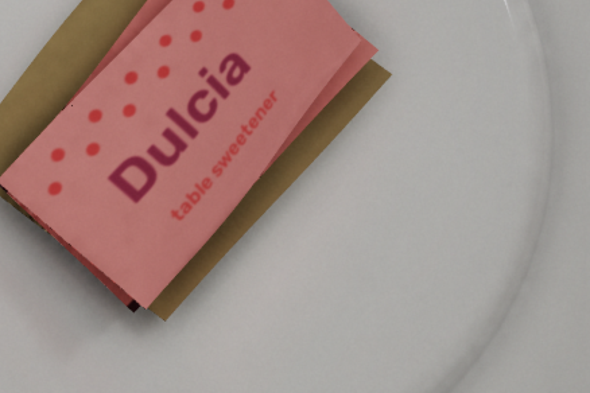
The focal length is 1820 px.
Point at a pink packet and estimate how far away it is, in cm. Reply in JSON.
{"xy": [253, 50], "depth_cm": 30.9}
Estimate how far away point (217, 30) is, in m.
0.31
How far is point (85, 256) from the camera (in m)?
0.30
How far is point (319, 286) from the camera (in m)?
0.32
